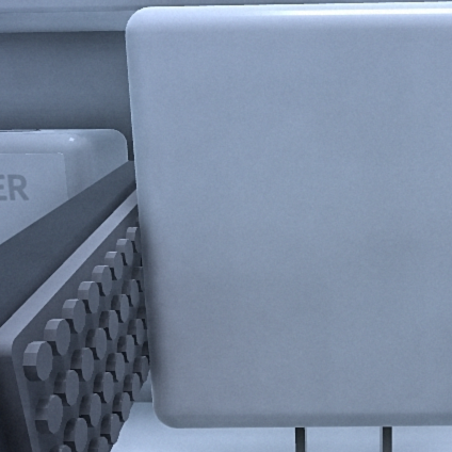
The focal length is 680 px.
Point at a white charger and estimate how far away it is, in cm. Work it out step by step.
Position in the image: (318, 178)
Endpoints: (340, 3), (348, 427)
Apparent size = √((348 - 340)² + (427 - 3)²) = 424 px
True size ≈ 5.0 cm
Distance from the camera = focal length · true size / apparent size = 680 · 5.0 / 424 = 8.0 cm
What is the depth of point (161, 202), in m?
0.079
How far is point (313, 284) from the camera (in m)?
0.081
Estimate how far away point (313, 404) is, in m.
0.084
